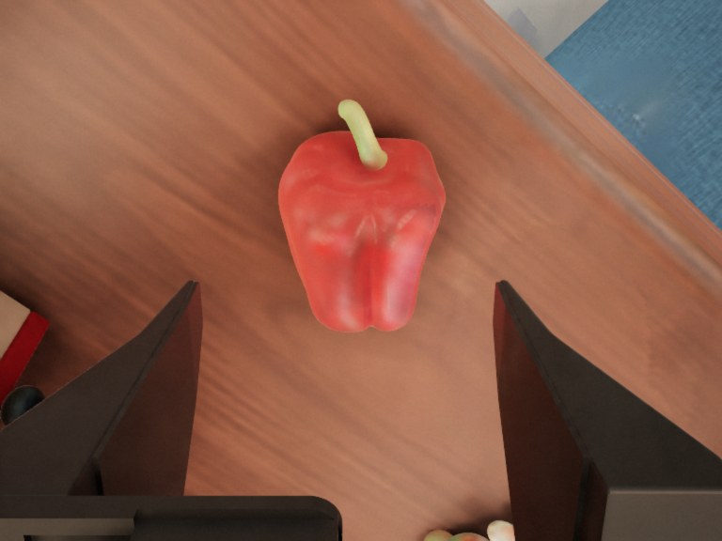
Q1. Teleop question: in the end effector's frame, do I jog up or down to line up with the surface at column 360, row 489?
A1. down

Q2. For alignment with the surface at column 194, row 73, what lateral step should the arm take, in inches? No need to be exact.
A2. 2 inches to the left

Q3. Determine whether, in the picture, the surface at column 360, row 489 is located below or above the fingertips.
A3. below

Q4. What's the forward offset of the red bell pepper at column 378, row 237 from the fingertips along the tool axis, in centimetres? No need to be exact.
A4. approximately 4 centimetres

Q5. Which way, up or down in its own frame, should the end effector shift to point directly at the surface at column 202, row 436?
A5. down

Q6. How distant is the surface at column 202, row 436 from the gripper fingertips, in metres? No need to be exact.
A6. approximately 0.16 metres

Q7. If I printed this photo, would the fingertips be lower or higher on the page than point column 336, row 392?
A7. higher

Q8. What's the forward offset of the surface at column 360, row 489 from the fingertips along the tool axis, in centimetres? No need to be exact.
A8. approximately 11 centimetres

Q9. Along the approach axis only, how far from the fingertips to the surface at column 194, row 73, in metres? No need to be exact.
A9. approximately 0.09 metres

